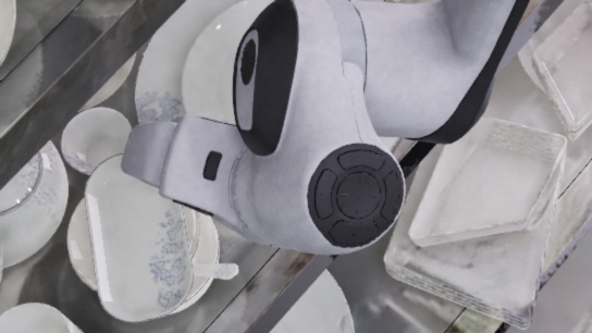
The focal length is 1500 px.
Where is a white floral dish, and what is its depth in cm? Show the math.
Location: (142, 255)
Edge pixels: (90, 243), (187, 229)
Size in pixels = sqrt((187 - 90)^2 + (243 - 229)^2) = 98 px
Actual size: about 8.6 cm
Depth = focal length * actual size / size in pixels = 1500 * 8.6 / 98 = 131.6 cm
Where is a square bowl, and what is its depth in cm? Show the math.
Location: (477, 173)
Edge pixels: (465, 239), (515, 122)
Size in pixels = sqrt((515 - 465)^2 + (239 - 122)^2) = 127 px
Actual size: about 14.6 cm
Depth = focal length * actual size / size in pixels = 1500 * 14.6 / 127 = 172.4 cm
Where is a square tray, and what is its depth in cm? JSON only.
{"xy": [571, 54], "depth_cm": 174.5}
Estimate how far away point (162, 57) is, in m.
1.466
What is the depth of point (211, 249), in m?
1.377
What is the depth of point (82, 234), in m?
1.335
